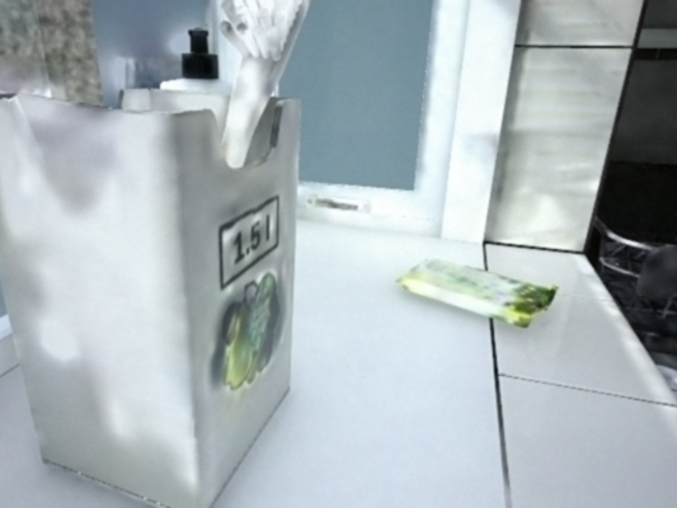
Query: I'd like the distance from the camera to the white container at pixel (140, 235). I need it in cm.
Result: ~16.2 cm
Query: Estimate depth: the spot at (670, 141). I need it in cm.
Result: ~85.9 cm
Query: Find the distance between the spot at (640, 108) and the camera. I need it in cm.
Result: ~85.2 cm
